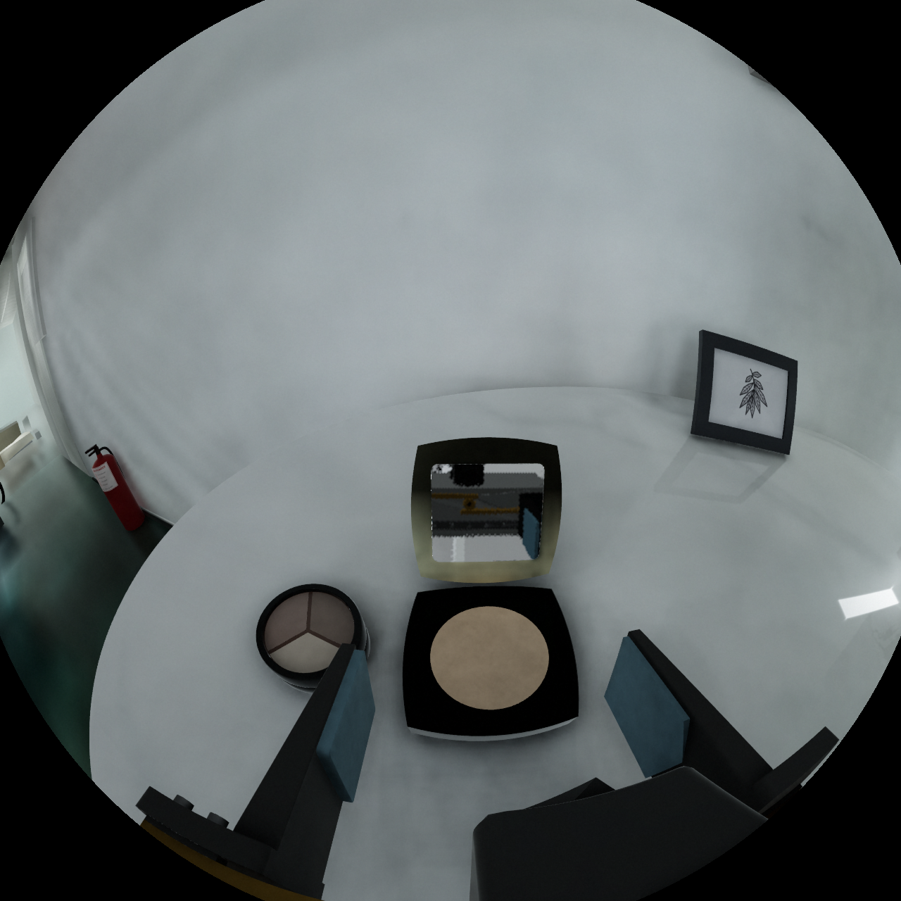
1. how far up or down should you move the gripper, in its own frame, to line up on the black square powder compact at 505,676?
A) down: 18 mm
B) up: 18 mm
A
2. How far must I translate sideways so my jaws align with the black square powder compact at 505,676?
Right: 7 mm
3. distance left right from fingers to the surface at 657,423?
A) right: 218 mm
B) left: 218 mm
A
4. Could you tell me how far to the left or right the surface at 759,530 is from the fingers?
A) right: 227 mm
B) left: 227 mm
A
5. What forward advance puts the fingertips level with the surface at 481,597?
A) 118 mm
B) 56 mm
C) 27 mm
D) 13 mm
B
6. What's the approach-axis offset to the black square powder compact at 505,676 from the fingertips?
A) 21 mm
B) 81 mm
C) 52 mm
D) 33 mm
A
